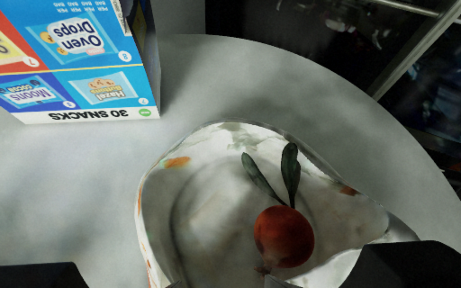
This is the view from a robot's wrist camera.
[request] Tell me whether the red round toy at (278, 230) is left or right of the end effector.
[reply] Right
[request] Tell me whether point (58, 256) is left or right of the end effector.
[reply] Left
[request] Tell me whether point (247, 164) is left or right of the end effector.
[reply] Right
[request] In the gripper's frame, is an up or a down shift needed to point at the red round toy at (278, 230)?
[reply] Down
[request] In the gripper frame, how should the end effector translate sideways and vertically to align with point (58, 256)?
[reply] Left: 8.4 inches; down: 3.4 inches
